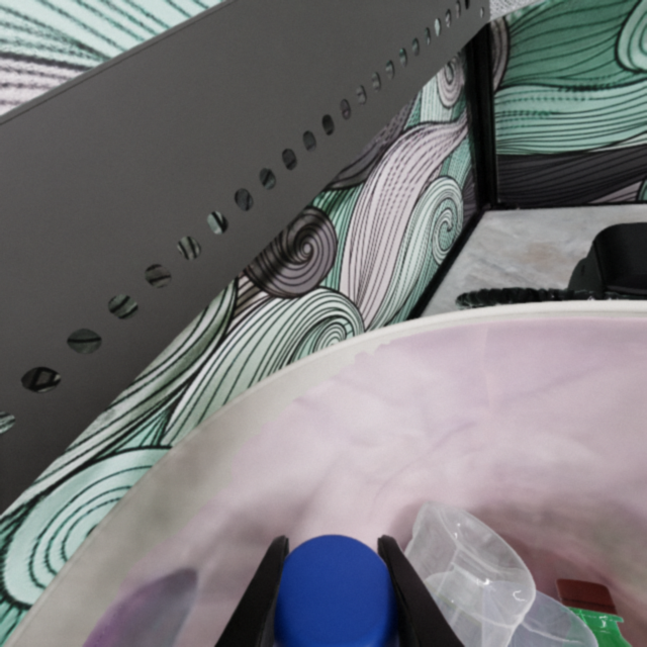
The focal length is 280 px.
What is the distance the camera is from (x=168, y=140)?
81 mm

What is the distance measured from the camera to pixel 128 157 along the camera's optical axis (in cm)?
7.5

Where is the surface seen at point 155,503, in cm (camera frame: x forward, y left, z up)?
(10.0, 5.9, -6.4)

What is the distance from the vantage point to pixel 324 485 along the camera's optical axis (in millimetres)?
142

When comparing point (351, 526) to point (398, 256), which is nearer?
point (351, 526)

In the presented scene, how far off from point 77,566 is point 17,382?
63 mm

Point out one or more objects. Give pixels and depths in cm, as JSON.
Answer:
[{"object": "bin", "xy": [194, 467], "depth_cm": 10.4}]

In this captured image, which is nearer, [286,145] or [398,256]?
[286,145]

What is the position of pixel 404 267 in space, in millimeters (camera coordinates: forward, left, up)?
(475, -137, 94)

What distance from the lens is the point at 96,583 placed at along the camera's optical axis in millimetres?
92

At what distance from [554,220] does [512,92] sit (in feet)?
0.73

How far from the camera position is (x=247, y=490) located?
122 mm

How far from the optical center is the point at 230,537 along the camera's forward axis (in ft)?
0.41

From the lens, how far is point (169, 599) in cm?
10.9

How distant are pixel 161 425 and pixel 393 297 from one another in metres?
0.37

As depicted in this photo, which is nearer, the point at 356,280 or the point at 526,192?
the point at 356,280

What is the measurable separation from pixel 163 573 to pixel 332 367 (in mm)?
101

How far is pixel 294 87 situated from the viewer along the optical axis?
10.4 centimetres
